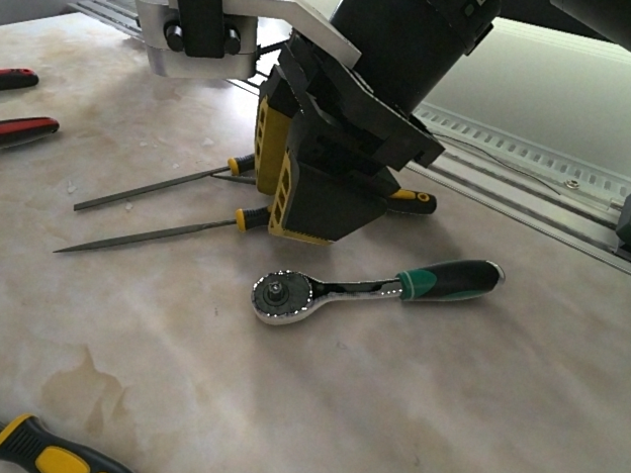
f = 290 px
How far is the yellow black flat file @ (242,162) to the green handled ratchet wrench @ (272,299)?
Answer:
approximately 5.1 in
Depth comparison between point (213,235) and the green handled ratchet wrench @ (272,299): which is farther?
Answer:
point (213,235)
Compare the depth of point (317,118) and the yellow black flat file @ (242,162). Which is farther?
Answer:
the yellow black flat file @ (242,162)
